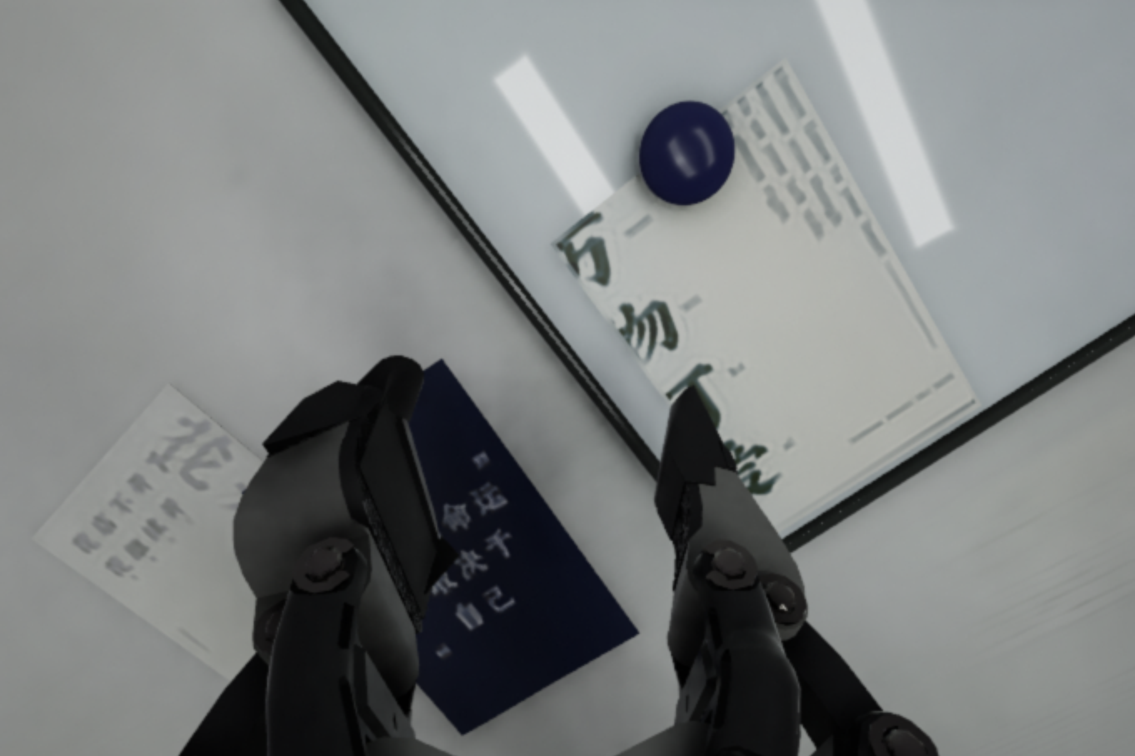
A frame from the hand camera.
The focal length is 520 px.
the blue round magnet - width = 3 cm.
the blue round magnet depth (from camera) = 16 cm.
